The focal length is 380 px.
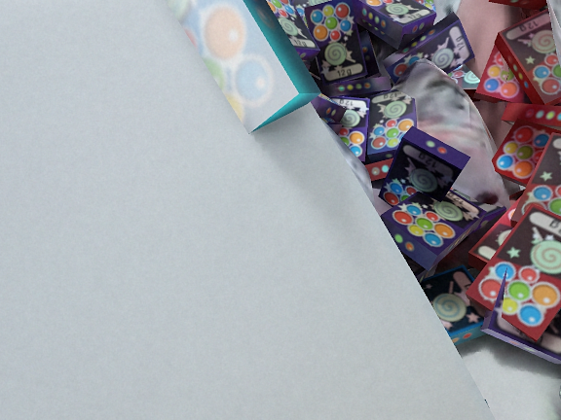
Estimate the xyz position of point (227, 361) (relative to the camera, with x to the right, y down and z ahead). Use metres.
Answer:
(-0.014, 0.040, 0.101)

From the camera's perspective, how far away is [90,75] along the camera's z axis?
0.104 meters

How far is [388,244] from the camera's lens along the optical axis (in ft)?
0.377

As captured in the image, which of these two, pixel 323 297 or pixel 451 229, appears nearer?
pixel 323 297

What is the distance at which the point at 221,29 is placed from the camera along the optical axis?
10.6 centimetres

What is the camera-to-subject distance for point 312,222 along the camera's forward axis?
11.1cm

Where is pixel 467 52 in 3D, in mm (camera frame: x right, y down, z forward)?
(182, -152, 353)

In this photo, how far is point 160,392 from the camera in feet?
0.319

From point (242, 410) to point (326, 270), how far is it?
0.043 m

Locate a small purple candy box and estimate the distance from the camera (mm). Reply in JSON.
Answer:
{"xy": [435, 226], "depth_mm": 255}

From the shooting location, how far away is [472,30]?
14.08 inches

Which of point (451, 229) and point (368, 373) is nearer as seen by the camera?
point (368, 373)

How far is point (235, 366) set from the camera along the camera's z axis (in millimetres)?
102

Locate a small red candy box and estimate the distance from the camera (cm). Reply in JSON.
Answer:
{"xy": [540, 292], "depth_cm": 21.7}

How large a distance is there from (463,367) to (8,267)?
12.9 centimetres

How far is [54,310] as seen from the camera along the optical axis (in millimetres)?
95

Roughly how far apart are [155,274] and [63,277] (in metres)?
0.021

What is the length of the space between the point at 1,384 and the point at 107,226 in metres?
0.041
